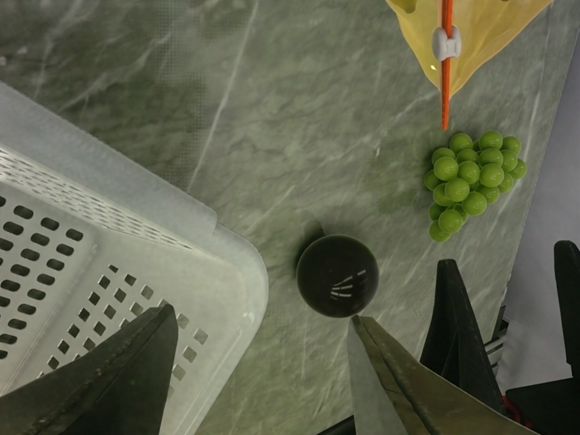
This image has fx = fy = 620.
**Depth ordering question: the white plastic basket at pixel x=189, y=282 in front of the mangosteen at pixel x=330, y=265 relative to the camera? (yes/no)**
Yes.

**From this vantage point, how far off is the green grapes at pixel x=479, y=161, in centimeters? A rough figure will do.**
51 centimeters.

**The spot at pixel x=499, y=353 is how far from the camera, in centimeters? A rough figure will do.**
79 centimeters.

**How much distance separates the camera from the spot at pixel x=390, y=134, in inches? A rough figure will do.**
19 inches.

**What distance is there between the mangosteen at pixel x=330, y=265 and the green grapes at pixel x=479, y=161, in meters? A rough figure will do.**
0.17 meters.

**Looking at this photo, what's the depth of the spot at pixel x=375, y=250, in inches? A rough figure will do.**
21 inches.

